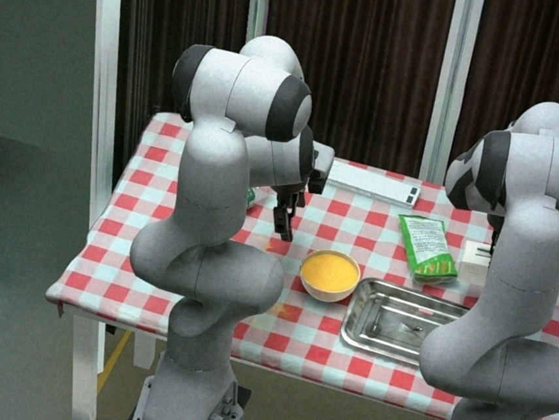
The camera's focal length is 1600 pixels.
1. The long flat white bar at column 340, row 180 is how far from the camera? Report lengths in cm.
approximately 329 centimeters
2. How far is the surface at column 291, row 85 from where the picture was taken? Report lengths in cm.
approximately 239 centimeters
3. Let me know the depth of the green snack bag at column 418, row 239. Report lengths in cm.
approximately 315 centimeters
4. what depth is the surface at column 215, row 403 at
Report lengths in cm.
approximately 273 centimeters
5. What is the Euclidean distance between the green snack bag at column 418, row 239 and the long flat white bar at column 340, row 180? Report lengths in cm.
approximately 23 centimeters
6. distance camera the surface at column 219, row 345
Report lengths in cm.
approximately 267 centimeters
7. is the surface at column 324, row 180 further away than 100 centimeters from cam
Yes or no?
yes
